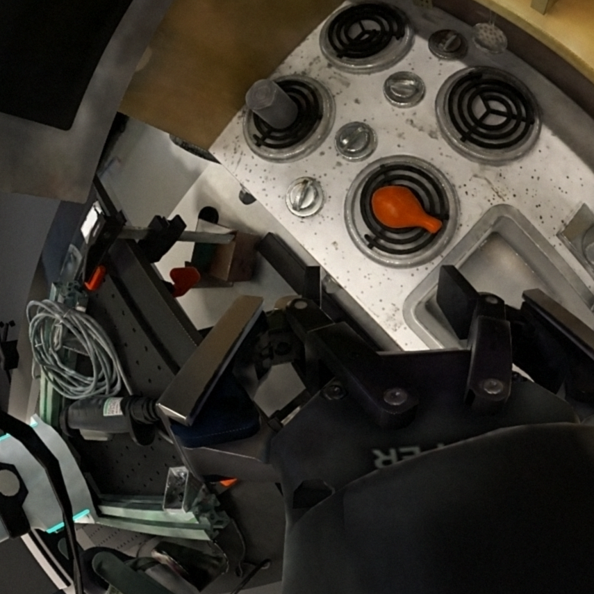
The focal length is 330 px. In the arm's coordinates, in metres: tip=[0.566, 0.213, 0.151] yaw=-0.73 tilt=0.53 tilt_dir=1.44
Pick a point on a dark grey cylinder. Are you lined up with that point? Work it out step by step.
Dark grey cylinder: pixel (266, 99)
Spot straight below the gripper: (408, 271)
Gap right in the image ≈ -0.141 m
Gap up in the image ≈ 0.200 m
Image right, in the arm's axes = (cos(yaw), sin(yaw)) = (cos(-0.73), sin(-0.73)) = (0.745, -0.667)
Image up, in the arm's axes = (-sin(yaw), cos(yaw)) = (0.667, 0.745)
Move = gap right × image right + gap up × image up = -0.141 × (0.745, -0.667) + 0.200 × (0.667, 0.745) = (0.028, 0.243) m
Target = tip + move = (0.566, 0.213) + (0.028, 0.243) = (0.594, 0.456) m
Distance to move = √(0.028² + 0.243²) = 0.245 m
Lined up (within 0.02 m)? 0.245 ≥ 0.02, so no
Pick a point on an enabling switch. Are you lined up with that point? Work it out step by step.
Enabling switch: pixel (117, 416)
Spot straight below the gripper: (408, 271)
Gap right in the image ≈ -0.269 m
Gap up in the image ≈ -0.147 m
Image right, in the arm's axes = (cos(yaw), sin(yaw)) = (cos(-0.73), sin(-0.73)) = (0.745, -0.667)
Image up, in the arm's axes = (-sin(yaw), cos(yaw)) = (0.667, 0.745)
Move = gap right × image right + gap up × image up = -0.269 × (0.745, -0.667) + (-0.147) × (0.667, 0.745) = (-0.298, 0.070) m
Target = tip + move = (0.566, 0.213) + (-0.298, 0.070) = (0.268, 0.283) m
Distance to move = √((-0.298)² + 0.070²) = 0.306 m
Lined up (within 0.02 m)? 0.306 ≥ 0.02, so no
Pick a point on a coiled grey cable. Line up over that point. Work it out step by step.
Coiled grey cable: pixel (51, 310)
Spot straight below the gripper: (408, 271)
Gap right in the image ≈ -0.339 m
Gap up in the image ≈ -0.035 m
Image right, in the arm's axes = (cos(yaw), sin(yaw)) = (cos(-0.73), sin(-0.73)) = (0.745, -0.667)
Image up, in the arm's axes = (-sin(yaw), cos(yaw)) = (0.667, 0.745)
Move = gap right × image right + gap up × image up = -0.339 × (0.745, -0.667) + (-0.035) × (0.667, 0.745) = (-0.276, 0.200) m
Target = tip + move = (0.566, 0.213) + (-0.276, 0.200) = (0.290, 0.413) m
Distance to move = √((-0.276)² + 0.200²) = 0.341 m
Lined up before the move (within 0.02 m)? 0.341 ≥ 0.02, so no
